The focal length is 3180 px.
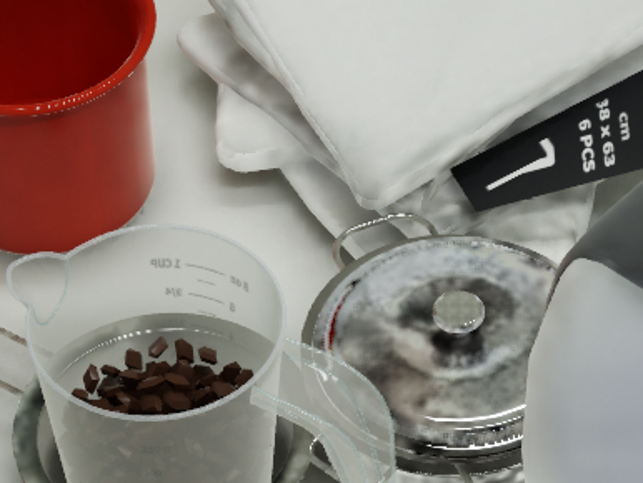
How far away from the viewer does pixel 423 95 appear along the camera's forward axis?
1109mm

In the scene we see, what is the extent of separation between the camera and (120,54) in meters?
1.155

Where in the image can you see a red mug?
[67,37]

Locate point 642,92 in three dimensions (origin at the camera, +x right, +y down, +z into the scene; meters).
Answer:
(0.112, -0.052, 1.115)

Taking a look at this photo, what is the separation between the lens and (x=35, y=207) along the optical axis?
1118mm

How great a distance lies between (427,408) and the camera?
3.346ft

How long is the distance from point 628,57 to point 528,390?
60.1 cm

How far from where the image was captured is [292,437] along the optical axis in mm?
1068

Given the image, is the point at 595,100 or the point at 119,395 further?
the point at 595,100

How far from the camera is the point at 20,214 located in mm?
1120

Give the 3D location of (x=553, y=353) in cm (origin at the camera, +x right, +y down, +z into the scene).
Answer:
(4.0, 1.9, 55.0)

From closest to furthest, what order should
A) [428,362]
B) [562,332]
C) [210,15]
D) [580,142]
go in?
1. [562,332]
2. [428,362]
3. [580,142]
4. [210,15]

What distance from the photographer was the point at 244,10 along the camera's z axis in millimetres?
1139

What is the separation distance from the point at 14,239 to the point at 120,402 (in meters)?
0.108

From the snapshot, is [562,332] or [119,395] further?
[119,395]

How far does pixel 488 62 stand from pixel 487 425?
15.2 centimetres

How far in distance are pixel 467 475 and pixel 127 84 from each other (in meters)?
0.193

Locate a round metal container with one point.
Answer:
(317, 308)

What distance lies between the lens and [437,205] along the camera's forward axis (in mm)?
1108
